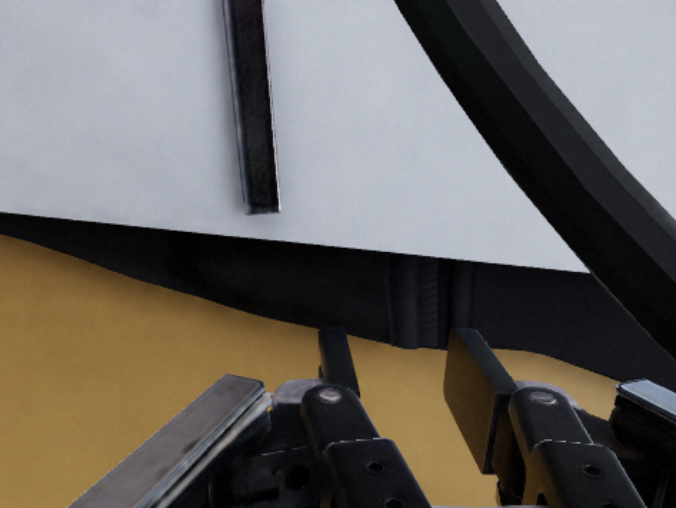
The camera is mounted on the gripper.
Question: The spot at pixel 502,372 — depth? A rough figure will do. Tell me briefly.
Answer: Close to 14 cm.

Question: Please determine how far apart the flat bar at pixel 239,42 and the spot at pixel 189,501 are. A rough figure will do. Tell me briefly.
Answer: About 11 cm.

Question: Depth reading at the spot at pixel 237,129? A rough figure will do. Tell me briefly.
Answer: Around 16 cm.

